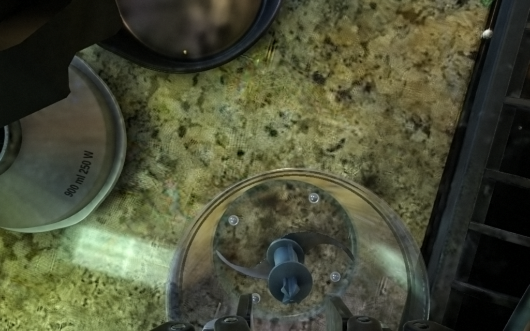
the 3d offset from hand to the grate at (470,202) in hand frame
Right 0.146 m, up 0.052 m and forward 0.088 m
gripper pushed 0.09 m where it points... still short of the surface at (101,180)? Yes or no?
No
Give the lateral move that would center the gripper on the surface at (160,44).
Left 0.096 m
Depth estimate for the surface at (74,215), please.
Roughly 0.249 m
